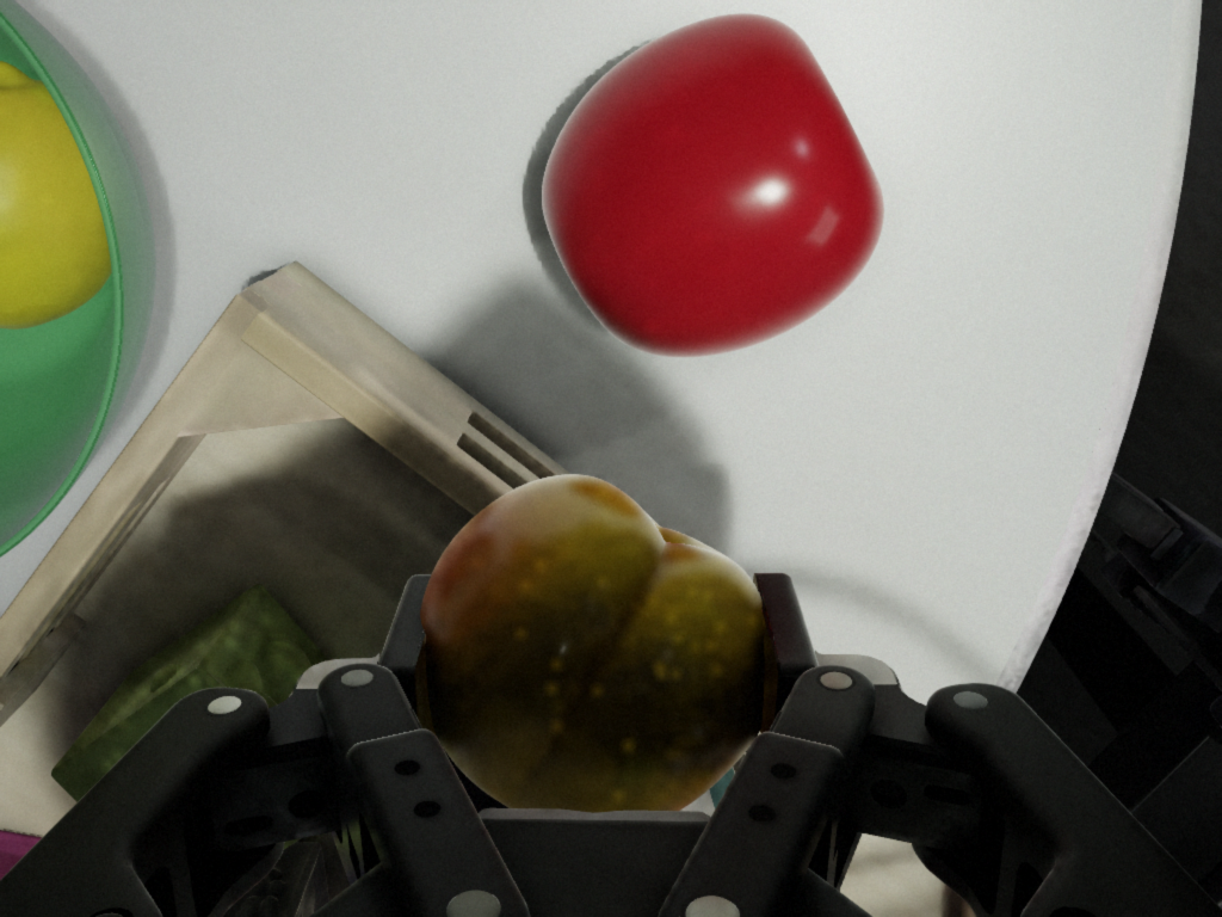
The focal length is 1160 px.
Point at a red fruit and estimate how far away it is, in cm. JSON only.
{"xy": [751, 161], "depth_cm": 23.8}
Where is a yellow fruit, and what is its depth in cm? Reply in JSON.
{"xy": [640, 674], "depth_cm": 17.7}
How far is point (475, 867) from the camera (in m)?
0.128
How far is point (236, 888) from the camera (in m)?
0.165
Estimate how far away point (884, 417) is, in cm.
32.9
